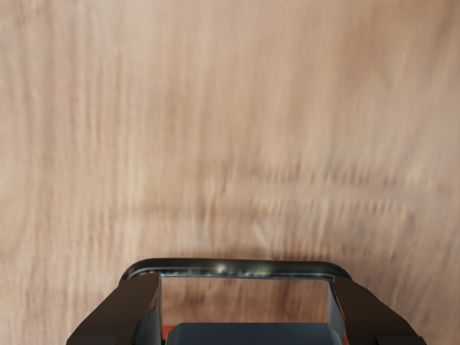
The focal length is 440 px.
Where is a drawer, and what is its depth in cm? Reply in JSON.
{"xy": [261, 270], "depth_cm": 18.6}
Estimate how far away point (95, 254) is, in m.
0.228
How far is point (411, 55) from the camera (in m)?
0.196
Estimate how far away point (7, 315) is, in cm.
24.0
